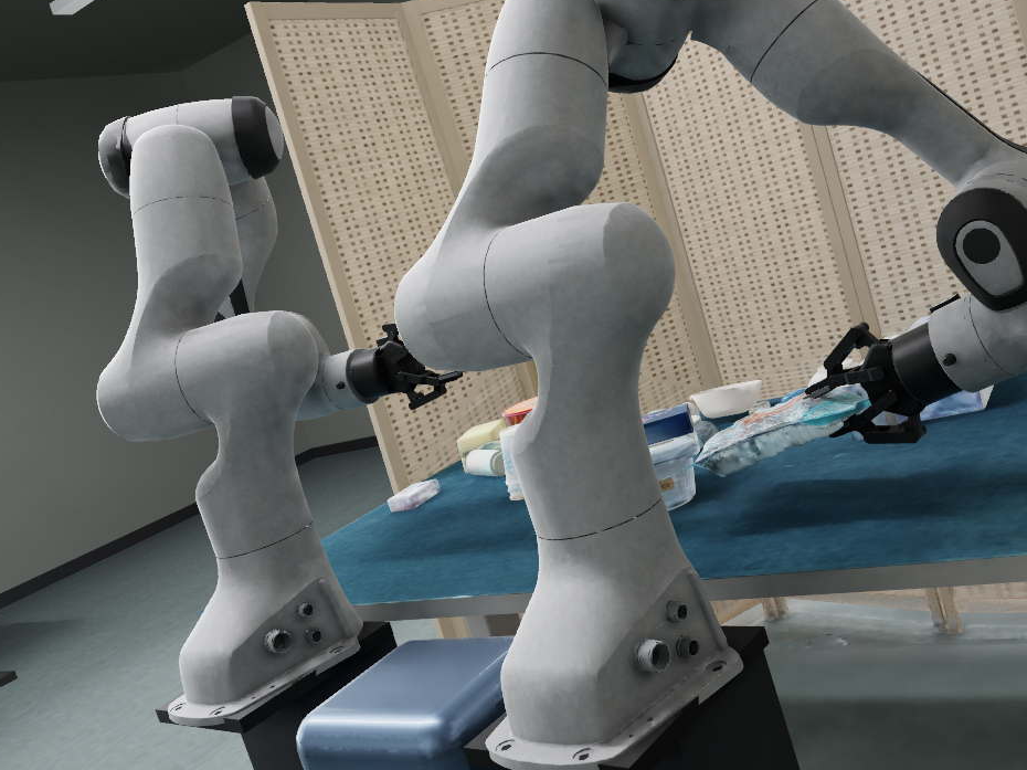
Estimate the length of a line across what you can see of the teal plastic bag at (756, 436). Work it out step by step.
Real size ≈ 19.0 cm
Edge pixels: (695, 460), (860, 396)
Size in pixels = √((860 - 695)² + (460 - 396)²) = 177 px
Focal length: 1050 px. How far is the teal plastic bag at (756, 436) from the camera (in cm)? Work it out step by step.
Distance = focal length · real size / size in pixels = 1050 · 19.0 / 177 = 112.7 cm
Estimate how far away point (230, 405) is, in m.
1.11
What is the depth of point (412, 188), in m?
2.31
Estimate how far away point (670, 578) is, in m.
0.83
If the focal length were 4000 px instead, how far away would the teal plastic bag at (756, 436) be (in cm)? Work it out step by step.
Distance = focal length · real size / size in pixels = 4000 · 19.0 / 177 = 429.4 cm
